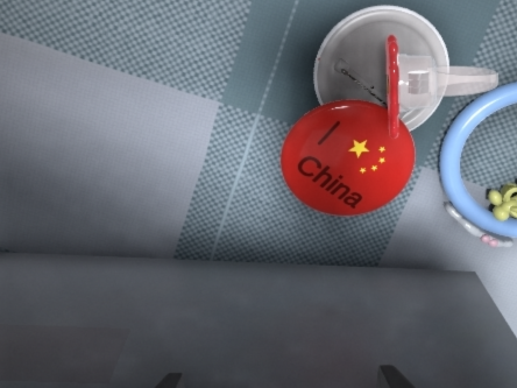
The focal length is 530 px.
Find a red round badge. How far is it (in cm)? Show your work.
Location: (348, 149)
Endpoints: (280, 157), (415, 157)
Span in pixels = 415 − 280 = 135 px
Physical span ≈ 4.5 cm
Depth = focal length × physical span / span in pixels = 530 × 4.5 / 135 = 17.7 cm
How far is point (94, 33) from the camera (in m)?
0.17
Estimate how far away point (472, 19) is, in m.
0.17
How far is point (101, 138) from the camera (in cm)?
17.9
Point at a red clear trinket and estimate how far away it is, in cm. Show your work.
Location: (426, 83)
Endpoints: (386, 86), (498, 84)
Span in pixels = √((498 − 386)² + (86 − 84)²) = 112 px
Physical span ≈ 3.1 cm
Depth = focal length × physical span / span in pixels = 530 × 3.1 / 112 = 14.7 cm
